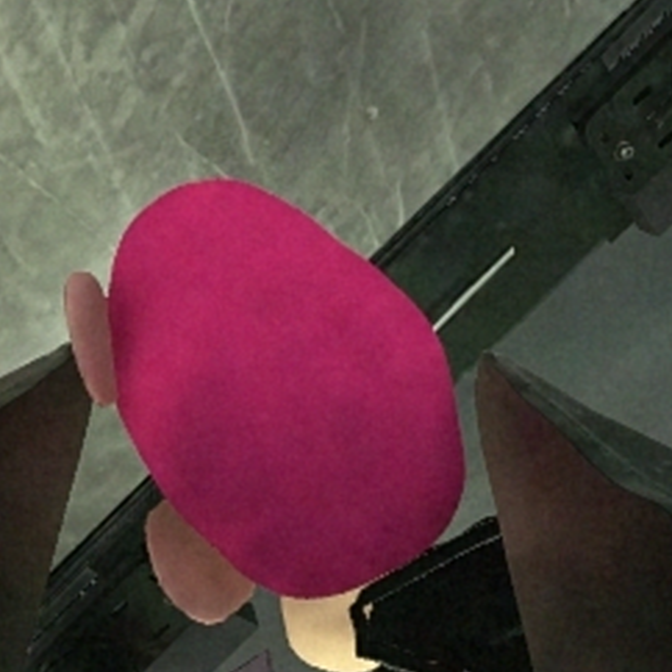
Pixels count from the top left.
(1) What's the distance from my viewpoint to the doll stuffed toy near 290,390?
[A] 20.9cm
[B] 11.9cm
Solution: [B]
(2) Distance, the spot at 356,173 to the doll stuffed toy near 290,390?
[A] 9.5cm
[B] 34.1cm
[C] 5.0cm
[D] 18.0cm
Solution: [B]
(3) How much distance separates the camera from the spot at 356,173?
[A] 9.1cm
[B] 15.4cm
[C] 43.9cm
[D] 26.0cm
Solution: [C]
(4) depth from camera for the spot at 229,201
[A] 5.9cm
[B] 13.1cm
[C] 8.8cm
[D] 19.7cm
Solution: [B]
